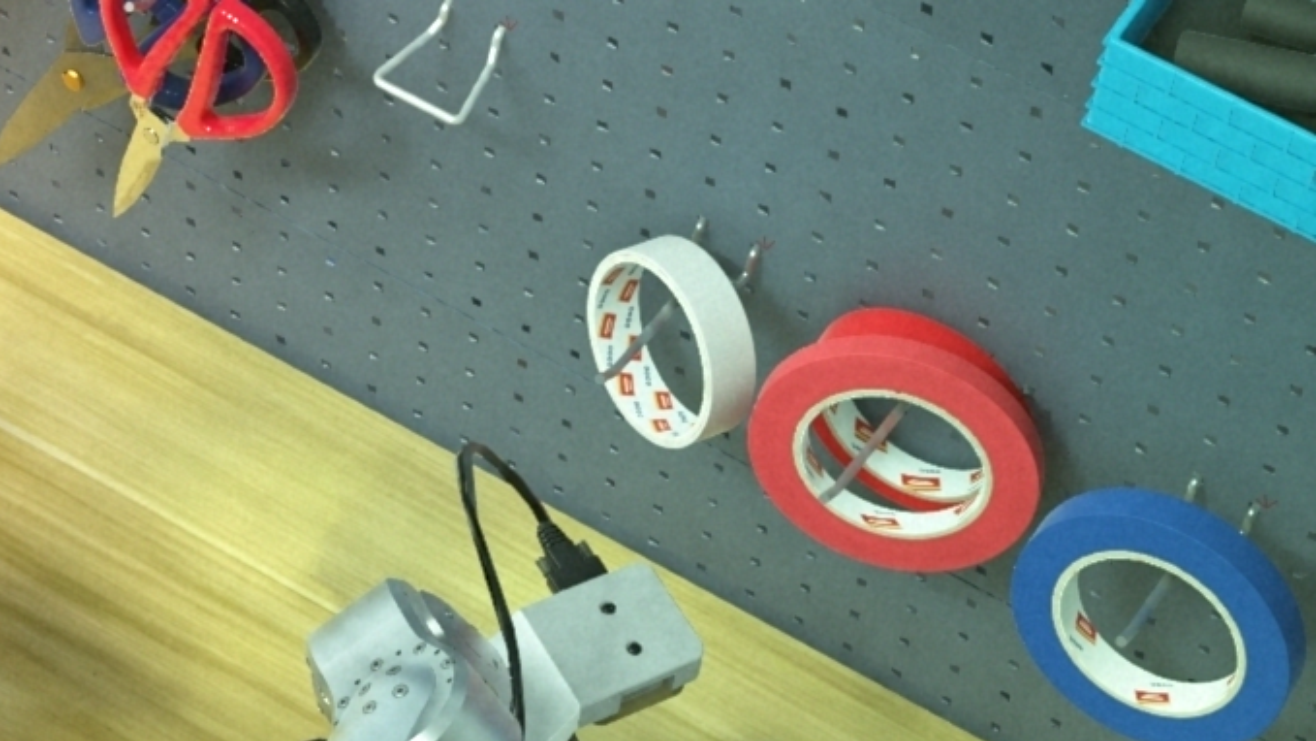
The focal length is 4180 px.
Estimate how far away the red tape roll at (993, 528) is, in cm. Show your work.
True size ~ 11.4 cm
Edge pixels: (754, 405), (1038, 500)
Size in the image = sqrt((1038 - 754)**2 + (500 - 405)**2) = 299 px
Distance from the camera = focal length * true size / size in the image = 4180 * 11.4 / 299 = 159.4 cm
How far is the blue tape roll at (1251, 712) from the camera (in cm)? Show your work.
True size ~ 11.2 cm
Edge pixels: (1033, 536), (1284, 704)
Size in the image = sqrt((1284 - 1033)**2 + (704 - 536)**2) = 302 px
Distance from the camera = focal length * true size / size in the image = 4180 * 11.2 / 302 = 155.0 cm
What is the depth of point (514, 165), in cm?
166.5
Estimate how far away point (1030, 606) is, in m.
1.585
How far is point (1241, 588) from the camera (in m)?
1.523
